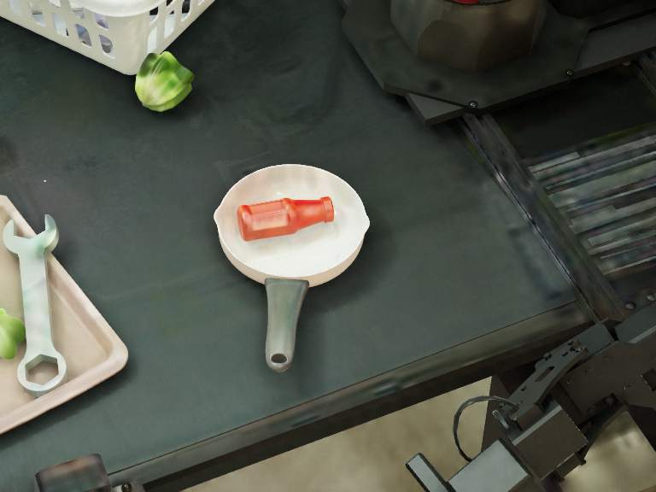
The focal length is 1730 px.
distance between the green toy at (174,79) and pixel (416,305) (centimetres): 29
pixel (399,117) observed depth (centimetres): 147
pixel (189,362) z-depth (centimetres): 130
the green toy at (174,79) depth beyond pixel (168,455) (centimetres): 21
spatial distance the red toy at (272,225) to pixel (168,455) (centimetres): 21
farther target (pixel (37,483), the red toy at (272,225)): red toy at (272,225)
pixel (416,305) distance to camera (centimetres): 134
pixel (260,295) observed depth (centimetres): 134
